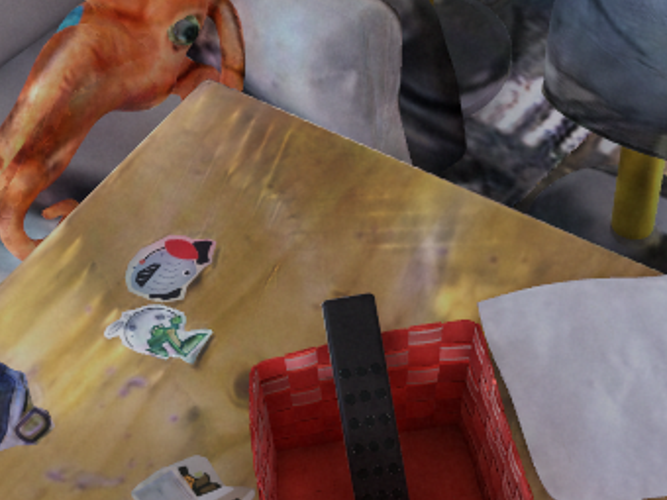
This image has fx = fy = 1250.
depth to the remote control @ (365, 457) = 64 centimetres
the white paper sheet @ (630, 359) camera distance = 74 centimetres
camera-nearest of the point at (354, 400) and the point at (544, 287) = The point at (354, 400)
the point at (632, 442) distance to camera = 71 centimetres
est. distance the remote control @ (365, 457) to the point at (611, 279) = 22 centimetres
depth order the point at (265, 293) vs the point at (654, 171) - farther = The point at (654, 171)
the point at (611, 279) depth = 78 centimetres
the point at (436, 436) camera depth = 71 centimetres
